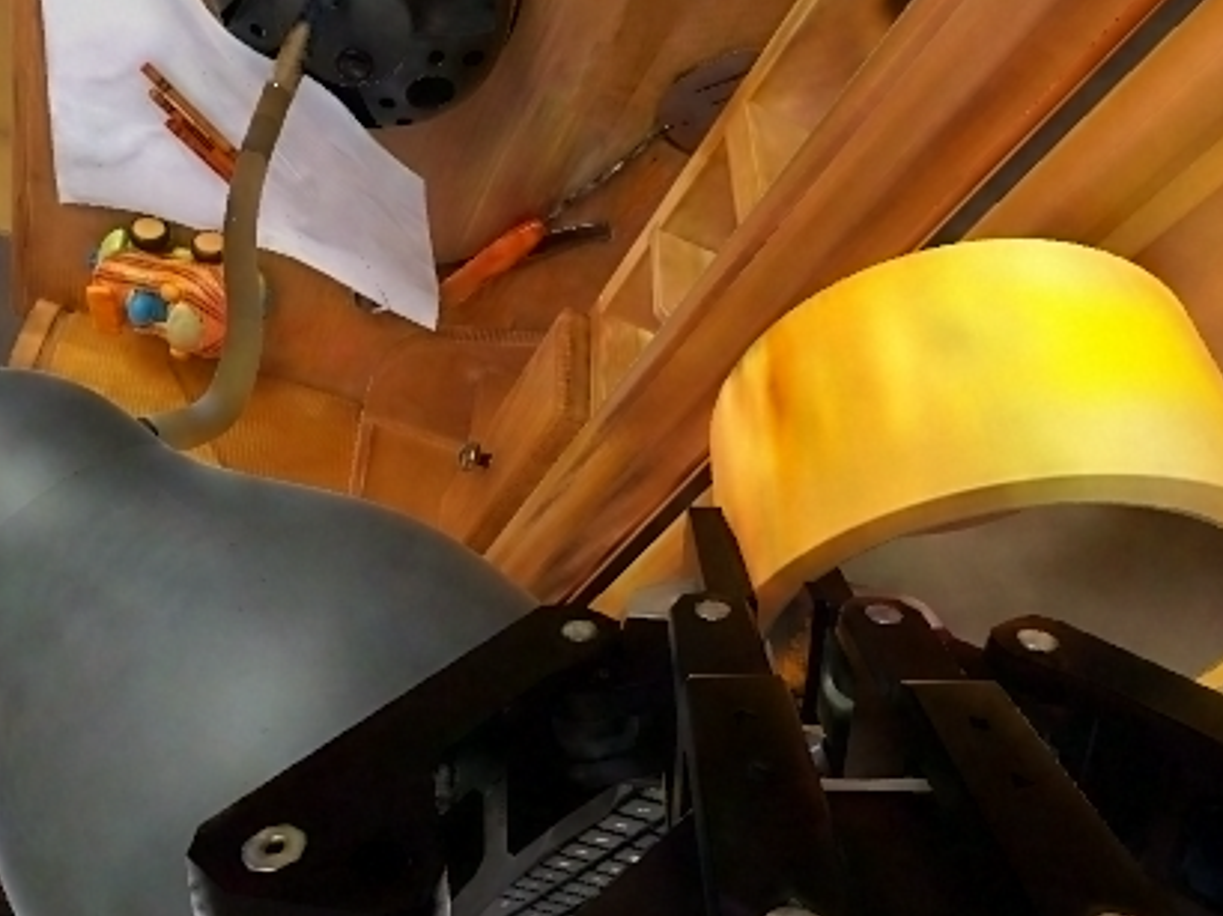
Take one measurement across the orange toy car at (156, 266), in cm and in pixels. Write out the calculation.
Actual size ~ 8.6 cm
Endpoints: (156, 218), (156, 333)
Size in pixels = 333 - 218 = 115 px
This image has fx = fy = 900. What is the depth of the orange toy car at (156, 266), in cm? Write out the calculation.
Distance = focal length * actual size / size in pixels = 900 * 8.6 / 115 = 67.3 cm
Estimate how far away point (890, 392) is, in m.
0.13
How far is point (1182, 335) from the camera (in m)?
0.14
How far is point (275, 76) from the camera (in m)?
0.38
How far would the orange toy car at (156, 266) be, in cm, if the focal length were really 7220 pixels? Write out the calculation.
Distance = focal length * actual size / size in pixels = 7220 * 8.6 / 115 = 539.9 cm
